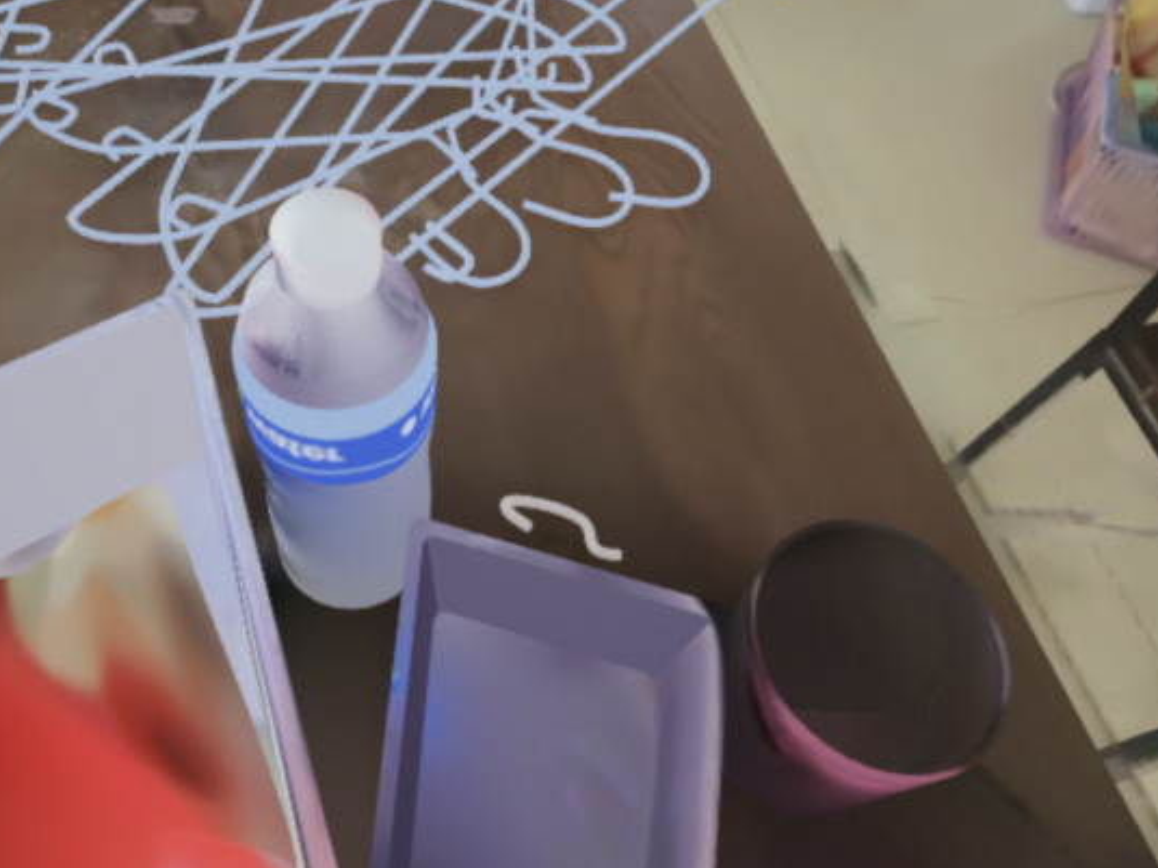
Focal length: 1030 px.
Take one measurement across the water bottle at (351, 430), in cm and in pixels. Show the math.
Actual size ≈ 6.3 cm
Edge pixels: (251, 438), (432, 424)
Apparent size = √((432 - 251)² + (438 - 424)²) = 182 px
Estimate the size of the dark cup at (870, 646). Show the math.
Actual size ≈ 9.4 cm
Edge pixels: (863, 802), (876, 523)
Apparent size = √((876 - 863)² + (802 - 523)²) = 279 px
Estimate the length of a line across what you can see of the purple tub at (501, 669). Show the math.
Actual size ≈ 11.5 cm
Edge pixels: (381, 776), (718, 816)
Apparent size = √((718 - 381)² + (816 - 776)²) = 339 px
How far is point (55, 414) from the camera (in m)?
0.405
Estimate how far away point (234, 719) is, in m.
0.330
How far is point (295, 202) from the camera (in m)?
0.300
